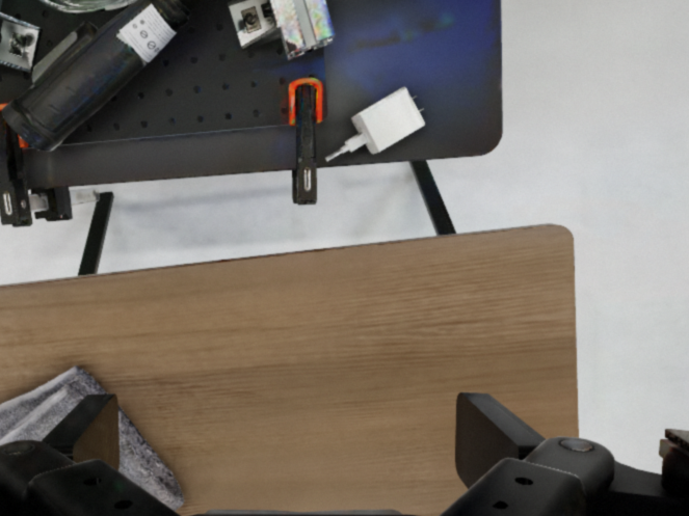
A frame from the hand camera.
In the picture from the camera on the wrist, what's the up/down difference between the white charger and the gripper's direction line? Give it in cm. Count down as positive.
=> -13.7
What is the current distance between the fingertips and the black cylinder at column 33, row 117? Give it in cm.
=> 41.0
How far do the fingertips need to slide left or right to match up with the point at column 308, row 162? Give it in cm. Use signs: + is right.
=> 3.4
What's the distance to the point at column 308, row 162 from the camera position? Give it in cm.
=> 49.9
How should I move, left or right, to get my gripper in line with the white charger?
=> right
